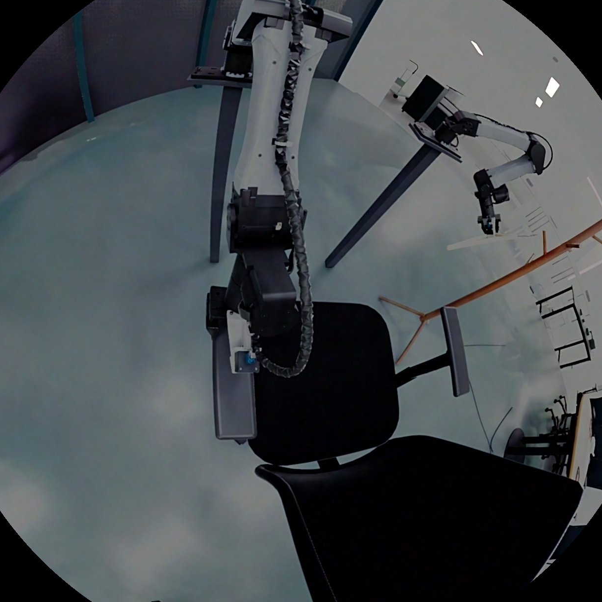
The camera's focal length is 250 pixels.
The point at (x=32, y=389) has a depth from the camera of 64.1 cm.
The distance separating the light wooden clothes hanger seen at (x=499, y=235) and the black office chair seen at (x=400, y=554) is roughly 89.7 cm.
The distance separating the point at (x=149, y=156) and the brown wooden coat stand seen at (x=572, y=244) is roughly 221.1 cm.
